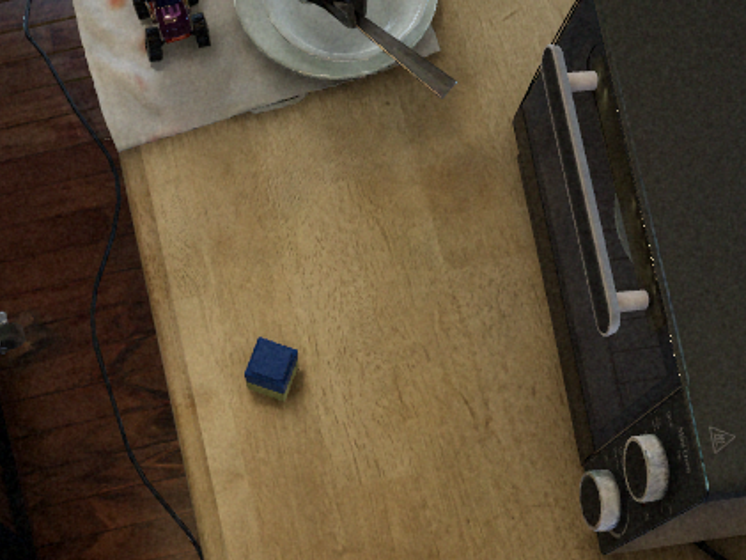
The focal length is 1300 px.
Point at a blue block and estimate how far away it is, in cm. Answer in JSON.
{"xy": [264, 365], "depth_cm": 98.1}
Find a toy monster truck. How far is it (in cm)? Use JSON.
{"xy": [181, 27], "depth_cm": 106.1}
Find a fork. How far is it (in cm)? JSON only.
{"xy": [388, 41], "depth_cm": 102.2}
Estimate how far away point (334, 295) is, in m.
1.04
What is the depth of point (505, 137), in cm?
106.6
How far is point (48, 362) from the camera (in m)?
2.00
